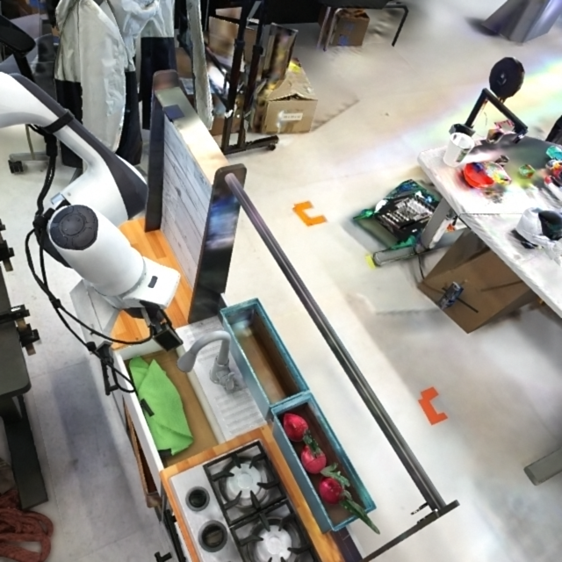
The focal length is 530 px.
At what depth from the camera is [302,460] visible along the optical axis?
1.065 m

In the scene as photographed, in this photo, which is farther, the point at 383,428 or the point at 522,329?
the point at 522,329

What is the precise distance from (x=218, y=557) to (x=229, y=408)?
0.322m

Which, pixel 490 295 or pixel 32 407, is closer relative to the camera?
pixel 32 407

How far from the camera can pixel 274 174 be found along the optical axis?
267.8 centimetres

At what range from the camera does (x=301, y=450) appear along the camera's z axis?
3.625 ft

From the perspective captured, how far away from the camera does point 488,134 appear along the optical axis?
6.832 feet

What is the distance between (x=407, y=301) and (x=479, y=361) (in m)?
0.384

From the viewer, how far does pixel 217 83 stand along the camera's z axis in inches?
104.63

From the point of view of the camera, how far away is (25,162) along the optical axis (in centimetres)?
240.6

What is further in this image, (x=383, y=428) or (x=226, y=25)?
(x=226, y=25)

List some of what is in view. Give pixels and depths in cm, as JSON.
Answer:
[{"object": "blue planter bin", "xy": [252, 322], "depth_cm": 128.9}, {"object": "faucet", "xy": [187, 358], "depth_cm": 113.3}, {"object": "toy radish", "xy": [291, 428], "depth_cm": 108.7}, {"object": "stove knob", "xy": [212, 531], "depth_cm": 105.8}]

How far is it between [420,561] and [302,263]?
122.3 centimetres

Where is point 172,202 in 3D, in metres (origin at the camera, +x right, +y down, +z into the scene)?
(-0.286, -0.207, 1.397)

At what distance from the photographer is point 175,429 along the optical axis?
50.01 inches

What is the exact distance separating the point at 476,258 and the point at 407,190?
586 mm

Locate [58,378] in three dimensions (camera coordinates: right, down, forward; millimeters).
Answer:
(-763, 336, 1815)

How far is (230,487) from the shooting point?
44.32 inches
